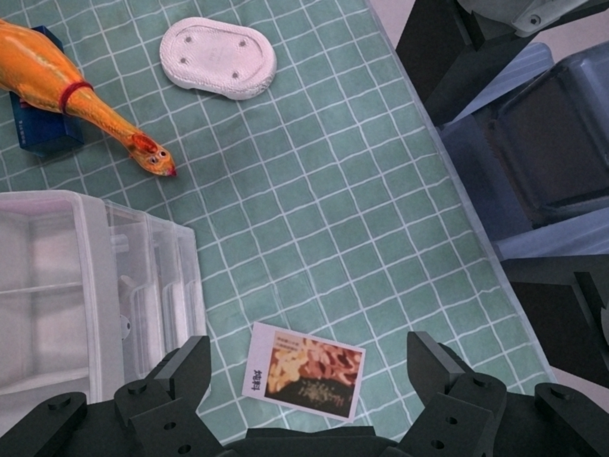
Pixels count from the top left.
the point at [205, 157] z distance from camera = 43.9 cm
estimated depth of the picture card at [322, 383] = 39.8 cm
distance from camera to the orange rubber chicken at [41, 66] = 37.0 cm
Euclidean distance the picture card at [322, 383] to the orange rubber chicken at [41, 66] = 50.4 cm
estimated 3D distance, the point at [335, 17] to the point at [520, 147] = 37.8 cm
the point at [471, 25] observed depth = 45.0 cm
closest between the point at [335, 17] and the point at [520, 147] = The point at [335, 17]
